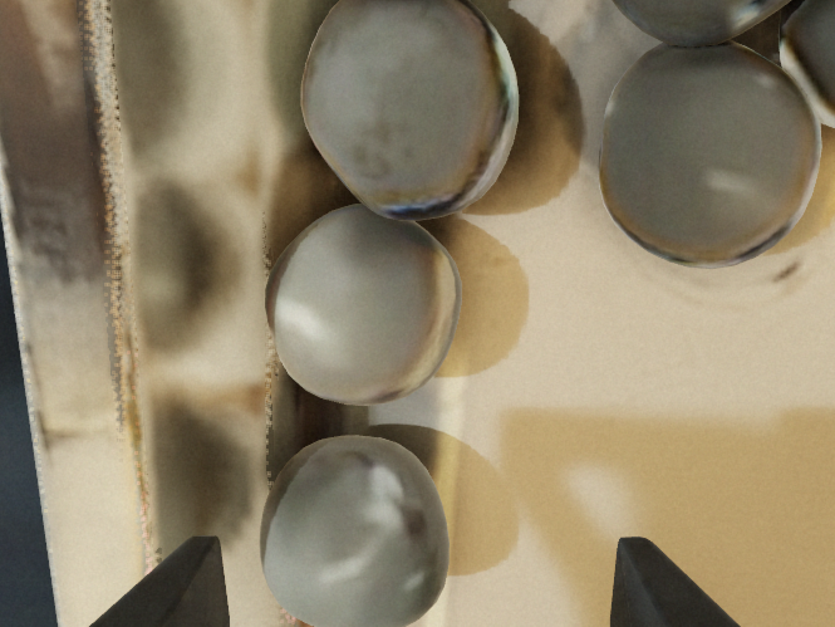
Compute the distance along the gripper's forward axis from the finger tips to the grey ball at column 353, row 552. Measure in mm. ~30 millimetres
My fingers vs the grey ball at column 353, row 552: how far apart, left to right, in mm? left by 9 millimetres
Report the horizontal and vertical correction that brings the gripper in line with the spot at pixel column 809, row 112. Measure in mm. right by 47 millimetres, up by 40 millimetres
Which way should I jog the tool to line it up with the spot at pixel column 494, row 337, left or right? right
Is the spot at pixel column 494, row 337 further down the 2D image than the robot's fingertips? no
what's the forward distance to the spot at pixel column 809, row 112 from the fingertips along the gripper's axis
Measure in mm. ~39 millimetres
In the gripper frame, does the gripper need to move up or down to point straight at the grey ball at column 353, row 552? down
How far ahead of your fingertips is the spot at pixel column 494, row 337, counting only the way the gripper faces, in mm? ~59 millimetres
